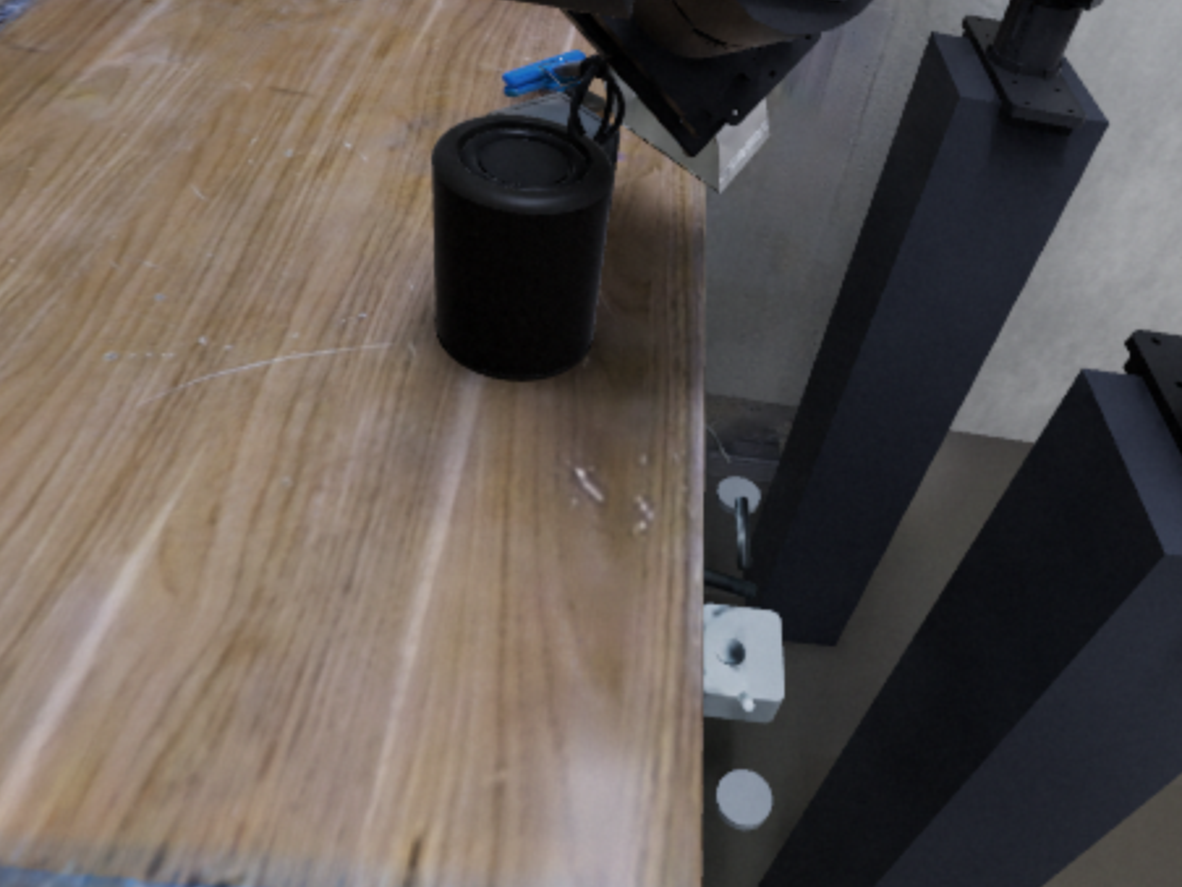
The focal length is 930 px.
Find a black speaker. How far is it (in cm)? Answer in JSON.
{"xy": [555, 202], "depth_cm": 39.0}
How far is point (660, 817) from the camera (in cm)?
32.1
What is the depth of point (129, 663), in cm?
32.5
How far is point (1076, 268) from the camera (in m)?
1.580
